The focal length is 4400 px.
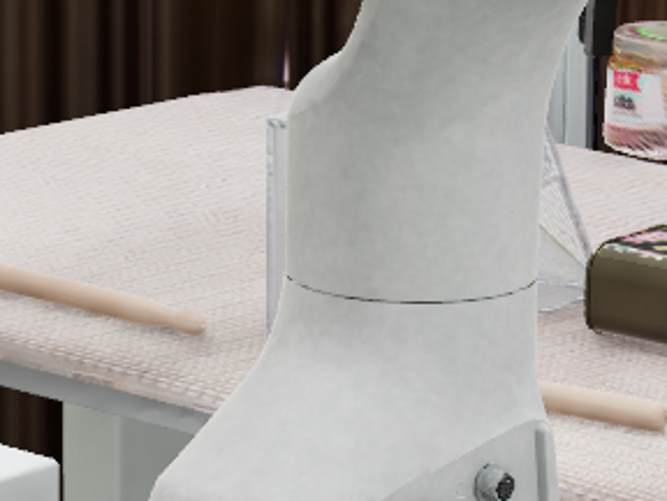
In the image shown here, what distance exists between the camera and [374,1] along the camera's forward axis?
1.830m

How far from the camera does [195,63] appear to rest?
309.8cm

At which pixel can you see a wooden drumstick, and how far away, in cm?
[72,295], 243.8 cm

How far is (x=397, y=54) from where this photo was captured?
72.14 inches

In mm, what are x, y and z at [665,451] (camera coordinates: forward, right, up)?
(2186, 165, -99)

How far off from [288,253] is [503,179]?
0.341ft

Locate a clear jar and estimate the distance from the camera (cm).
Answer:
(656, 128), 242.0 cm

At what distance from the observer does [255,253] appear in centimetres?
258.0

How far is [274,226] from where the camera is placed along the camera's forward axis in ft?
7.781

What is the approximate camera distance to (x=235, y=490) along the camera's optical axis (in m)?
1.847

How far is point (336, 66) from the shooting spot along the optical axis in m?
1.856

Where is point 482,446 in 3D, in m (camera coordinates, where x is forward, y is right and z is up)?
(1.872, 0.064, -0.083)

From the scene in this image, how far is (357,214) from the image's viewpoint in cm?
186.2

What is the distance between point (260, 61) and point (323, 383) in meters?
1.234

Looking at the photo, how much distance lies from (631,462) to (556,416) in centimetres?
8.9
